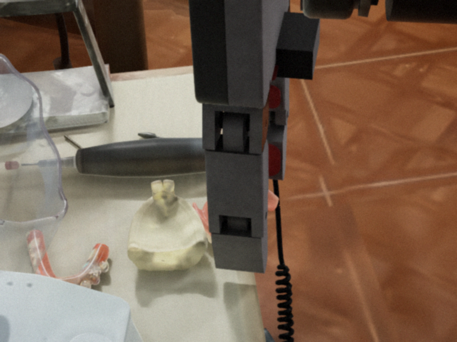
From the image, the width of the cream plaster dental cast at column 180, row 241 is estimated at 5.2 centimetres.
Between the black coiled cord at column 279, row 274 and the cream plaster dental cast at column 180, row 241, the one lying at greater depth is the black coiled cord.
